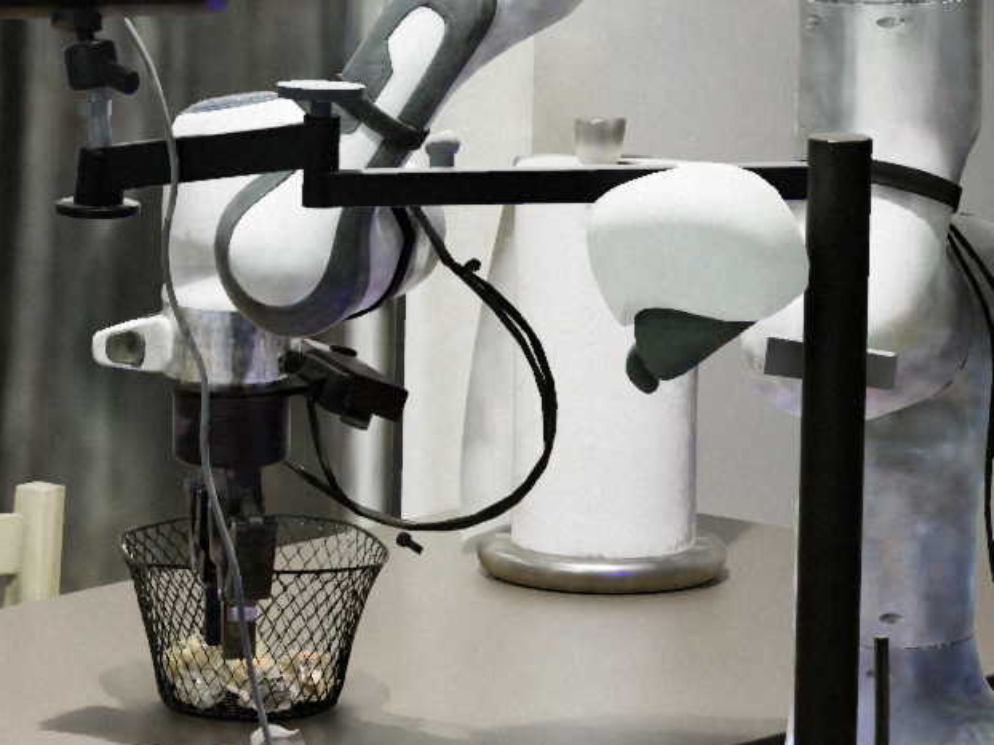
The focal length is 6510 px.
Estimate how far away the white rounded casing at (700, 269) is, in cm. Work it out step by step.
Actual size ≈ 11.1 cm
Edge pixels: (605, 302), (802, 235)
Size in pixels = √((802 − 605)² + (302 − 235)²) = 208 px
Depth = focal length × actual size / size in pixels = 6510 × 11.1 / 208 = 347.4 cm
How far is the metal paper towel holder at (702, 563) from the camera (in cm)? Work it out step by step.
Actual size ≈ 18.0 cm
Edge pixels: (477, 557), (725, 563)
Size in pixels = √((725 − 477)² + (563 − 557)²) = 248 px
Depth = focal length × actual size / size in pixels = 6510 × 18.0 / 248 = 472.5 cm
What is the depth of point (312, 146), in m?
3.504
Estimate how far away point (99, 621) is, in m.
4.588
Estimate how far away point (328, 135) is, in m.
3.502
